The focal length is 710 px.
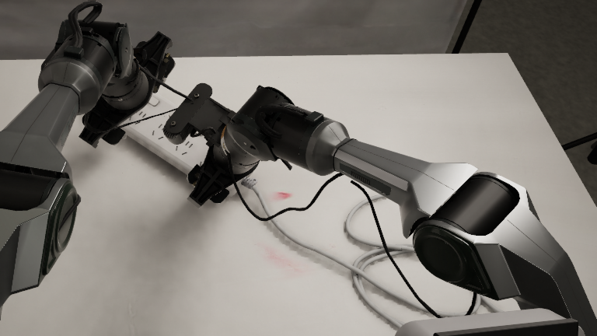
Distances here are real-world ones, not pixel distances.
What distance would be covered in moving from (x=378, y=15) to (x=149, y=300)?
0.950m

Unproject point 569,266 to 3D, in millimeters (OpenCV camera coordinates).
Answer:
(225, 82, 589)

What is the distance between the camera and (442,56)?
1251 mm

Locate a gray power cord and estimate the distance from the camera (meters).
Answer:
(392, 320), 0.883 meters

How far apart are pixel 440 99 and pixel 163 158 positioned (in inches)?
18.62

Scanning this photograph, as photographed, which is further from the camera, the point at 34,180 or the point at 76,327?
the point at 76,327

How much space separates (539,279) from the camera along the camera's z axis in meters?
0.580

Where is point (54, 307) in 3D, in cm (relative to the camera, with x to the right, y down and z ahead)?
(-28.4, 16.2, 82.6)

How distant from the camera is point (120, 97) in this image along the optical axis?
2.719 ft

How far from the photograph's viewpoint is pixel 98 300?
84.1 cm

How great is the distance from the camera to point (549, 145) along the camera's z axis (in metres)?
1.148

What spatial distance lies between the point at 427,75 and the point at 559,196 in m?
0.297

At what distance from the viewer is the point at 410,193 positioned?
0.625 metres

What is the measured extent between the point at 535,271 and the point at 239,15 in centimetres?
104.6

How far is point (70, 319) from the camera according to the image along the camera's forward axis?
82.0 cm

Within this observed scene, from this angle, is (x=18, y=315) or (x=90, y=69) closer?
(x=90, y=69)

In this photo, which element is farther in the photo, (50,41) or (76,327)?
(50,41)

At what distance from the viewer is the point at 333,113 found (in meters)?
1.111
